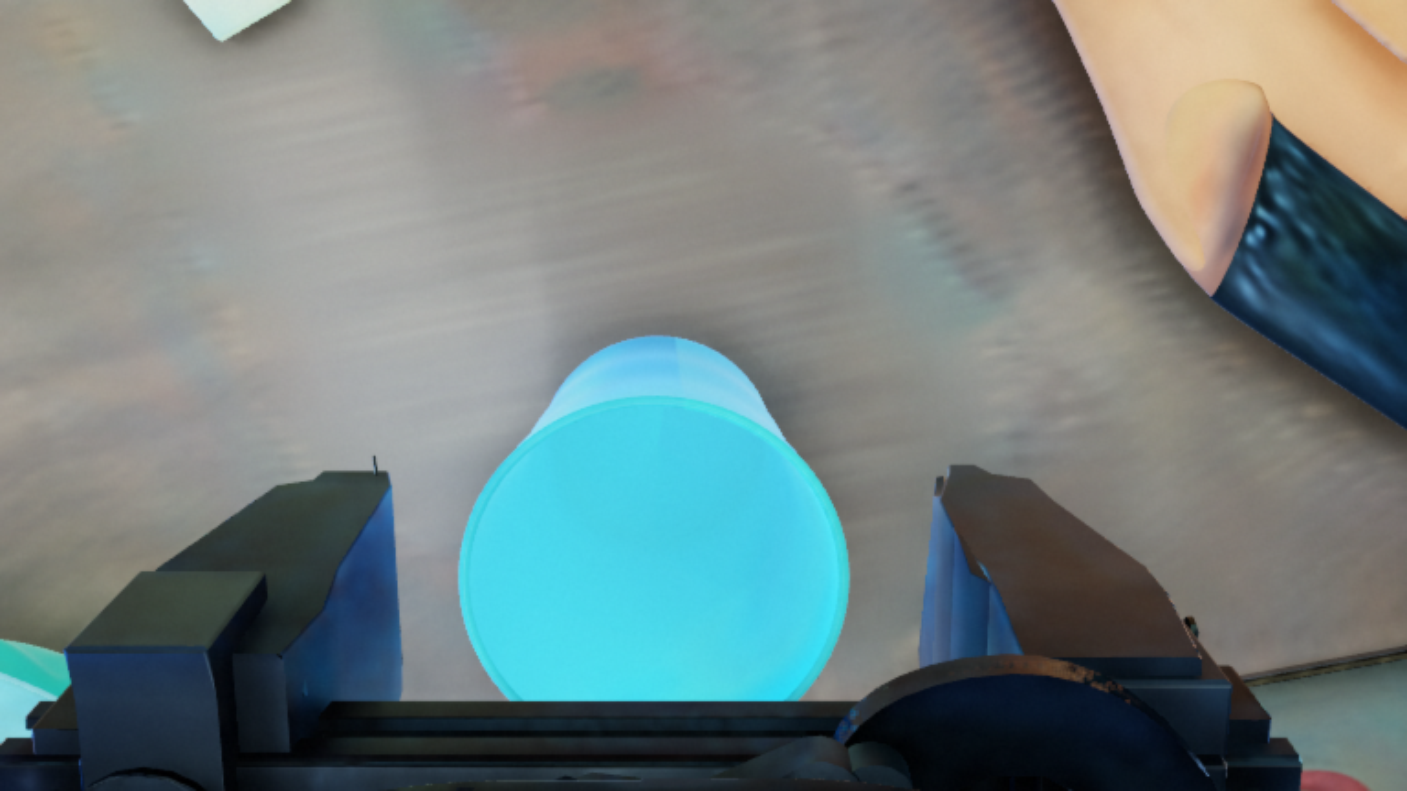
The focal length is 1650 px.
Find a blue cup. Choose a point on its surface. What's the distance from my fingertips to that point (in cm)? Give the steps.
Where the fingertips would meet: pixel (666, 582), depth ≈ 17.1 cm
Blue cup: pixel (565, 574), depth ≈ 21.6 cm
Forward = object depth − fingertip depth = 21.6 − 17.1 = 4.5 cm
Right of the fingertips ≈ -1.4 cm
Down from the fingertips ≈ 0.4 cm
Total distance = √(forward² + right² + down²) = √(4.5² + (-1.4)² + 0.4²) = 4.7 cm
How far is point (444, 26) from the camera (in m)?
0.22
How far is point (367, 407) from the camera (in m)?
0.23
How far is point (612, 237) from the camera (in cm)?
22.7
